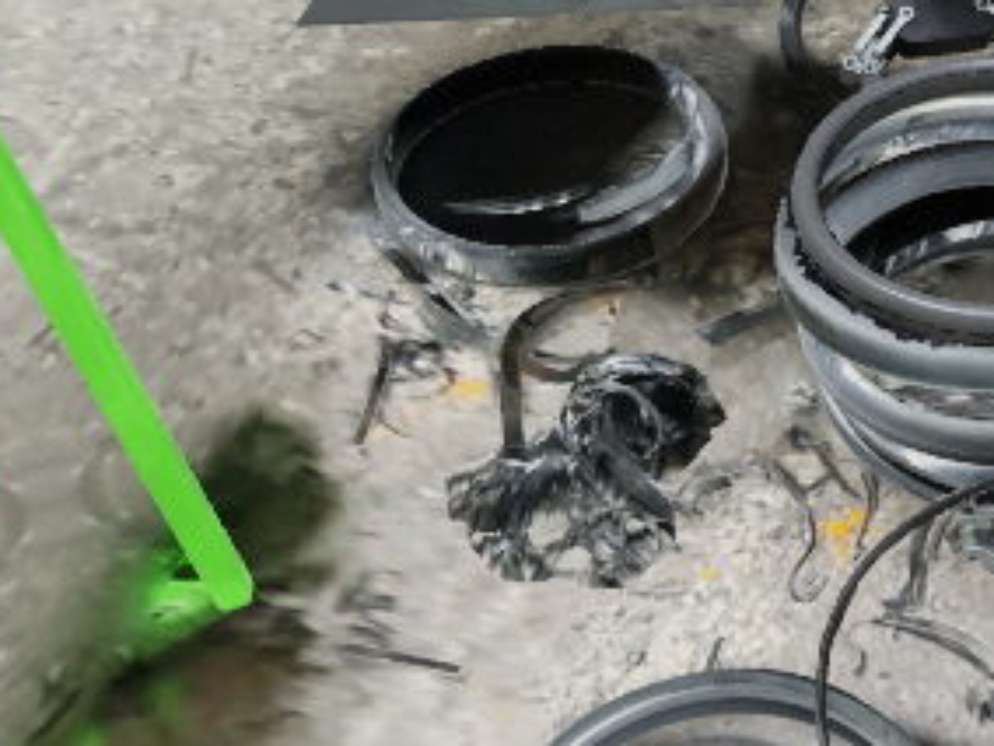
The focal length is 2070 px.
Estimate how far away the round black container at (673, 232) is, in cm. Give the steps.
True size ≈ 25.8 cm
Edge pixels: (374, 184), (727, 148)
Size in pixels = √((727 - 374)² + (184 - 148)²) = 355 px
Depth = focal length · true size / size in pixels = 2070 · 25.8 / 355 = 150.4 cm
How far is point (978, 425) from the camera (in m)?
1.15
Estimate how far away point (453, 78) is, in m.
1.61
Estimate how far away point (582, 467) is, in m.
1.31
